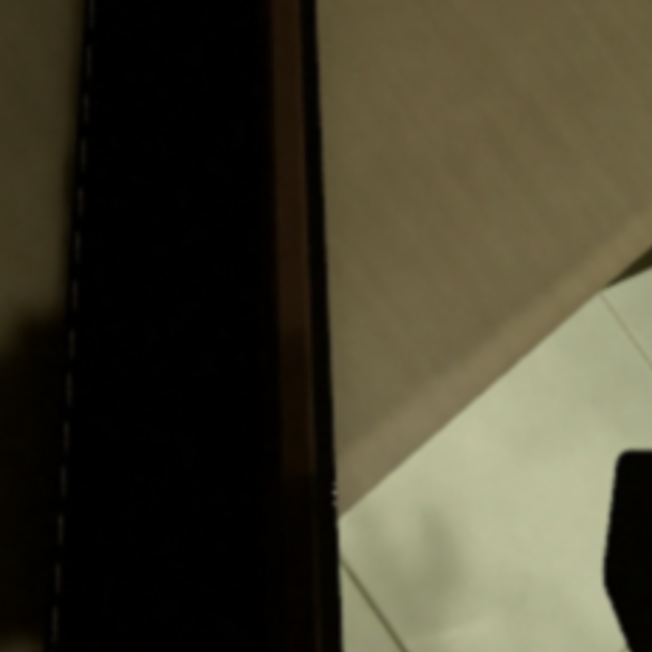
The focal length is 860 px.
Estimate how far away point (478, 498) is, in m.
1.089
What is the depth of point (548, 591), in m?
1.086
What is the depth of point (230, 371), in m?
0.226
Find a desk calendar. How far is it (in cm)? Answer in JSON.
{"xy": [230, 162], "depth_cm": 24.6}
